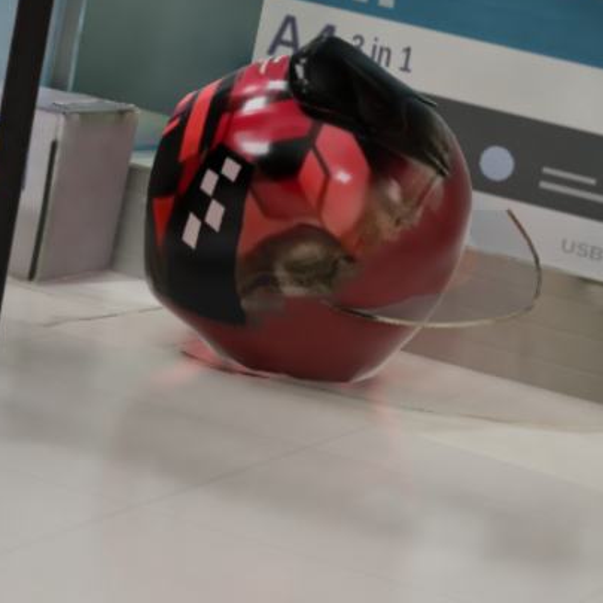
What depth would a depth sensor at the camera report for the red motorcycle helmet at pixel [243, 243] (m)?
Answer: 2.81
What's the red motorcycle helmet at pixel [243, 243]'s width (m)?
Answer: 0.28
